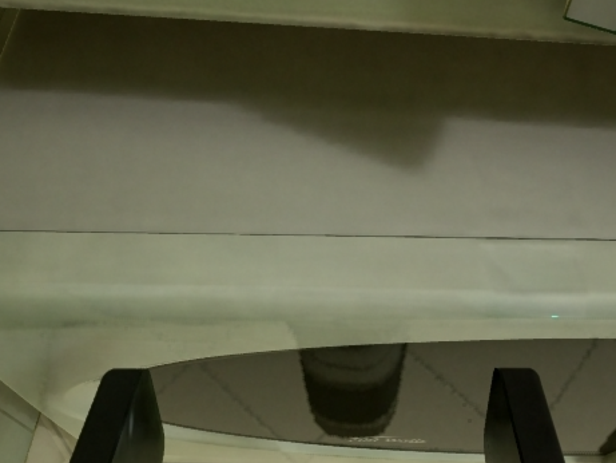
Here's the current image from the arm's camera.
Q: Does point x=548, y=27 or point x=412, y=382 sit farther from the camera?
A: Point x=412, y=382 is deeper.
Q: What's the camera's distance to point x=234, y=217? No need to be exact.
A: Close to 26 cm.
Q: Work out how far point x=210, y=66 is from the camera's viewpoint. No need to be exact.
A: The depth is 30 cm.
Q: Point x=40, y=403 is it farther from camera than point x=135, y=443?
A: Yep.
Q: Work out how far point x=20, y=323 is from the camera's viewpoint. No need to be exact.
A: It's roughly 27 cm from the lens.
